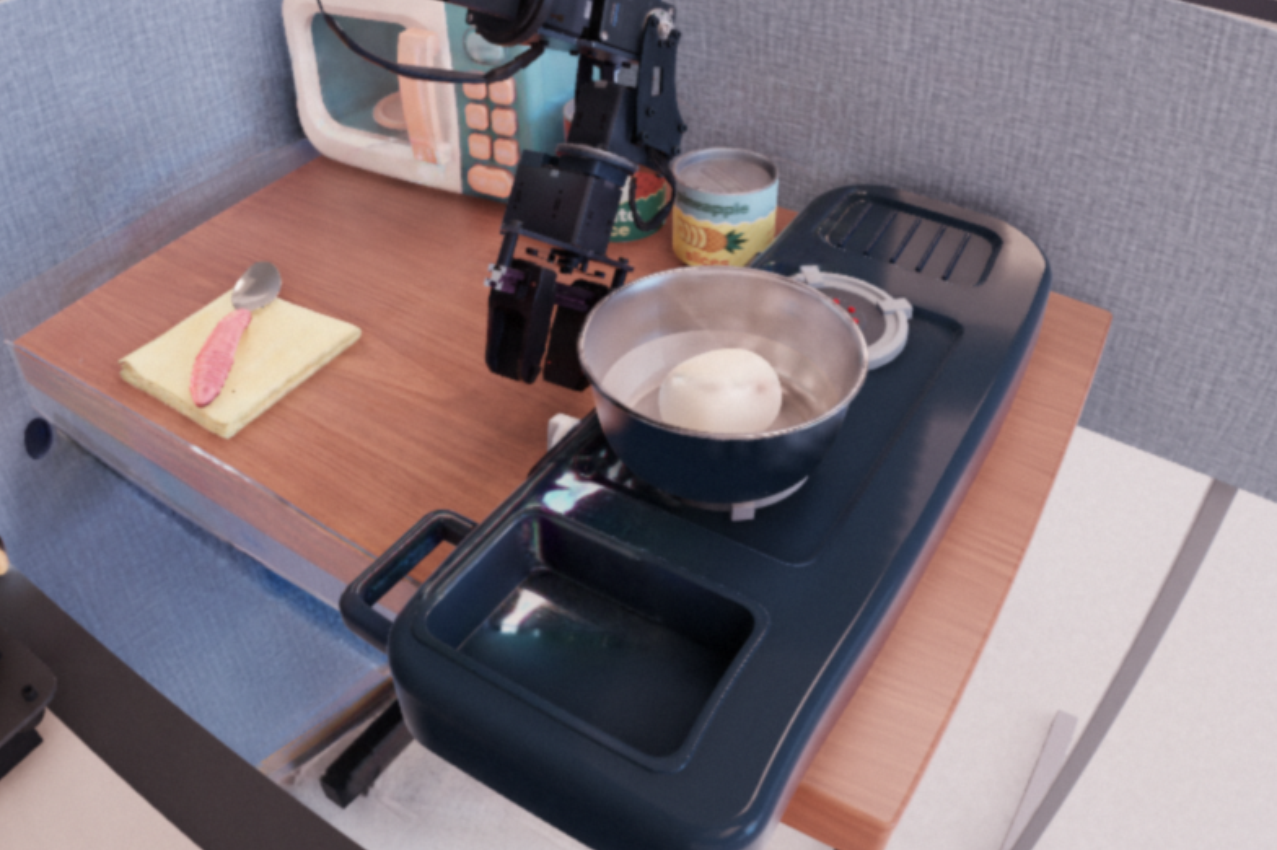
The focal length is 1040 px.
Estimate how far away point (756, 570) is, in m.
0.39
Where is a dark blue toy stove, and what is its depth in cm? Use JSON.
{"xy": [637, 722], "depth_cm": 37.5}
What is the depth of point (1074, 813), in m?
1.03
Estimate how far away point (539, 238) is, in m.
0.45
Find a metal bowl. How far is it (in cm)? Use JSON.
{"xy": [696, 468], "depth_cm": 38.7}
